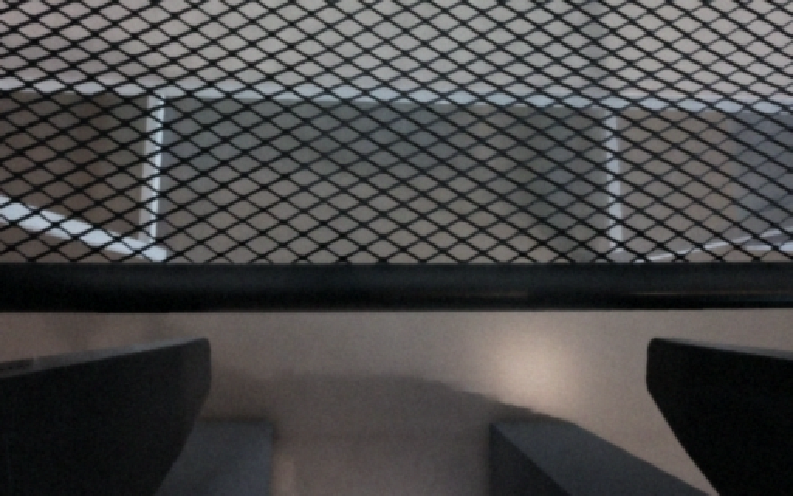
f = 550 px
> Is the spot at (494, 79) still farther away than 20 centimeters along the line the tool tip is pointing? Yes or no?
No.
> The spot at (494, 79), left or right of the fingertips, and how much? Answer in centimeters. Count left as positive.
-2.8
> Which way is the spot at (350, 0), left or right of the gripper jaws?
left
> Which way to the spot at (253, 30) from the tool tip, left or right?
left
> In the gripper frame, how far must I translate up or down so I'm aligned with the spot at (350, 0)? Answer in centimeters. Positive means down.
-10.2
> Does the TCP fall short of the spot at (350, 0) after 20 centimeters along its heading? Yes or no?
No.
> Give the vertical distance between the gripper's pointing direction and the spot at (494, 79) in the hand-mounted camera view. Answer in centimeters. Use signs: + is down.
-7.3
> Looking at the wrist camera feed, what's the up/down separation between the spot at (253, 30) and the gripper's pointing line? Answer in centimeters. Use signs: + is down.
-9.0
